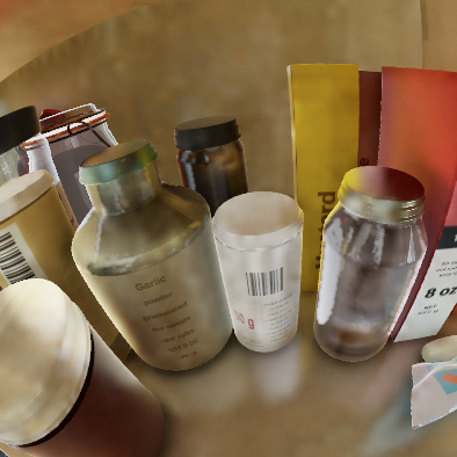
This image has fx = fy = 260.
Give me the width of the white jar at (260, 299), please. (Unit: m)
Approximately 0.034m.
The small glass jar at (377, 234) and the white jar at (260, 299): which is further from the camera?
That's the white jar.
